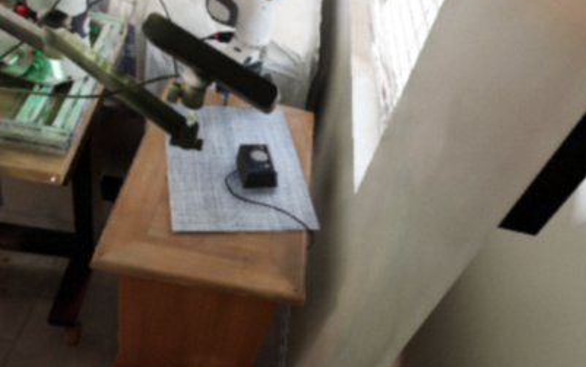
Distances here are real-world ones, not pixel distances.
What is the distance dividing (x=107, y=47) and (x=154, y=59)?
15.30 inches

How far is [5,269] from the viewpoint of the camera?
1653 millimetres

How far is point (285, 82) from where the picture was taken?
1.720m

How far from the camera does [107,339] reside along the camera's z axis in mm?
1566

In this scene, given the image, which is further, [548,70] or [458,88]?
[458,88]

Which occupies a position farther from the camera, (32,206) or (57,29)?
(32,206)

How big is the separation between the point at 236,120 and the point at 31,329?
2.822ft

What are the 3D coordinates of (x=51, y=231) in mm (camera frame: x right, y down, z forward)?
(-738, 148, 1621)

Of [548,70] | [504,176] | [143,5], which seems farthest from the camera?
[143,5]

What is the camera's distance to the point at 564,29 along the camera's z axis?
47.5cm

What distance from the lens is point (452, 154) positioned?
66.6cm

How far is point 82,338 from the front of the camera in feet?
5.094

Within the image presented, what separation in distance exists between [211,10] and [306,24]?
63.0 cm

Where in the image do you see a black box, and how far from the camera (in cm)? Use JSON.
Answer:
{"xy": [255, 163], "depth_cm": 121.6}

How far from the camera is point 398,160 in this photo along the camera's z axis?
0.889 meters

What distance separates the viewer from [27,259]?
169.6 centimetres

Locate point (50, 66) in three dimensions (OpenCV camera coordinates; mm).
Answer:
(-513, -247, 1128)

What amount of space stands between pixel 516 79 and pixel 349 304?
570mm
